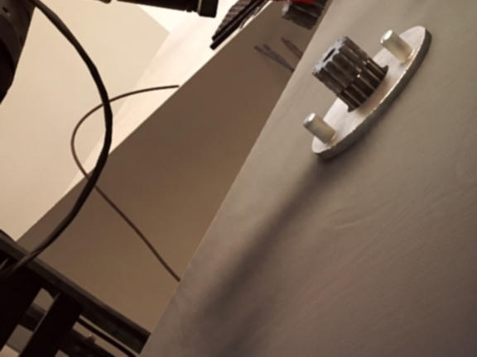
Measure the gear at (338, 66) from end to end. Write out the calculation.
Real size ~ 4.2 cm
Endpoints: (324, 84), (357, 45)
Size in pixels = sqrt((357 - 324)**2 + (84 - 45)**2) = 51 px
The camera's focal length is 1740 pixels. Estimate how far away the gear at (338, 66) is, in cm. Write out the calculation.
Depth = focal length * real size / size in pixels = 1740 * 4.2 / 51 = 143.3 cm
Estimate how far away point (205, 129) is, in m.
2.95
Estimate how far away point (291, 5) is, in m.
1.37
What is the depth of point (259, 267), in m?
1.35
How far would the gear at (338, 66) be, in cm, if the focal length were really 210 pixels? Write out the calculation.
Depth = focal length * real size / size in pixels = 210 * 4.2 / 51 = 17.3 cm
